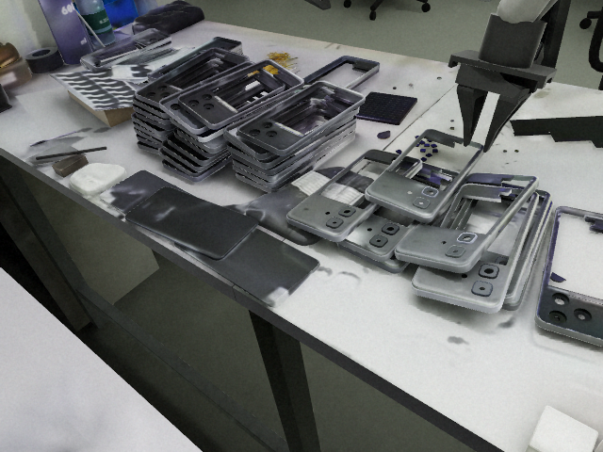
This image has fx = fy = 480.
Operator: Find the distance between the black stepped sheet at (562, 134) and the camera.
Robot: Approximately 25.4 in.
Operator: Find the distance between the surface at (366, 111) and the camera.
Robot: Approximately 29.4 in.
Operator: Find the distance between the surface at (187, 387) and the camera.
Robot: Approximately 50.2 in.
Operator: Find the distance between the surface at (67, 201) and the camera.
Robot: Approximately 50.7 in.
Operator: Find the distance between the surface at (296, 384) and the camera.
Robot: Approximately 26.8 in.
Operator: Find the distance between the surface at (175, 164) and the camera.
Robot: Approximately 26.3 in.
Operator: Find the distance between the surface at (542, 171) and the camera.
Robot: About 23.4 in.
